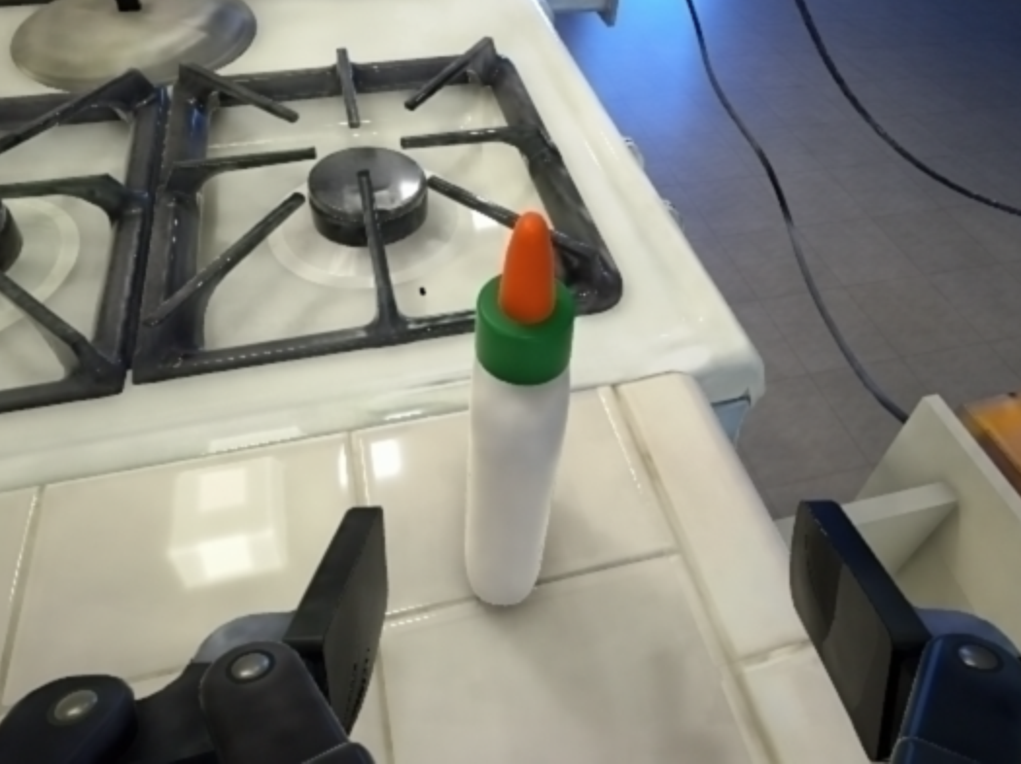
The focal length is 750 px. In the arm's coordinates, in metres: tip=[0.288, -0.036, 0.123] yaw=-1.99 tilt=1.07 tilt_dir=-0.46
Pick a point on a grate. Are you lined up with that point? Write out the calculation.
Grate: at (123, 280)
Going straight down, the gripper lands at: (538, 719)
Error right in the picture ≈ -0.201 m
Error up in the picture ≈ 0.190 m
Picture right, in the arm's axes = (cos(yaw), sin(yaw)) = (cos(-1.99), sin(-1.99)) = (-0.407, -0.913)
Picture up, in the arm's axes = (-sin(yaw), cos(yaw)) = (0.913, -0.407)
Move = error right * picture right + error up * picture up = -0.201 * (-0.407, -0.913) + 0.190 * (0.913, -0.407) = (0.255, 0.106) m
Goal = tip + move = (0.288, -0.036) + (0.255, 0.106) = (0.543, 0.070) m
Distance to move = sqrt(0.255^2 + 0.106^2) = 0.276 m
Lined up (within 0.02 m)? 0.276 >= 0.02, so no
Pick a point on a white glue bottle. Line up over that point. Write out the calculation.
White glue bottle: at (500, 416)
Going straight down, the gripper lands at: (538, 719)
Error right in the picture ≈ -0.017 m
Error up in the picture ≈ 0.040 m
Picture right, in the arm's axes = (cos(yaw), sin(yaw)) = (cos(-1.99), sin(-1.99)) = (-0.407, -0.913)
Picture up, in the arm's axes = (-sin(yaw), cos(yaw)) = (0.913, -0.407)
Move = error right * picture right + error up * picture up = -0.017 * (-0.407, -0.913) + 0.040 * (0.913, -0.407) = (0.043, -0.001) m
Goal = tip + move = (0.288, -0.036) + (0.043, -0.001) = (0.331, -0.037) m
Distance to move = sqrt(0.043^2 + (-0.001)^2) = 0.043 m
Lined up before the move (within 0.02 m)? 0.043 >= 0.02, so no
